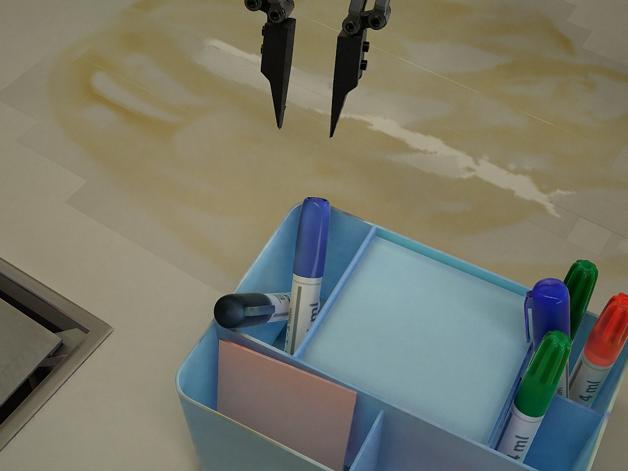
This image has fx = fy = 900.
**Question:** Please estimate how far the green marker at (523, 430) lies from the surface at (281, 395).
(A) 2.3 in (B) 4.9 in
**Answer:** B

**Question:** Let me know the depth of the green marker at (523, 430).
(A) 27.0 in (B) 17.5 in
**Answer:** B

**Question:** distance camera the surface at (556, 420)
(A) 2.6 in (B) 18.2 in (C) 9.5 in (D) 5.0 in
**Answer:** B

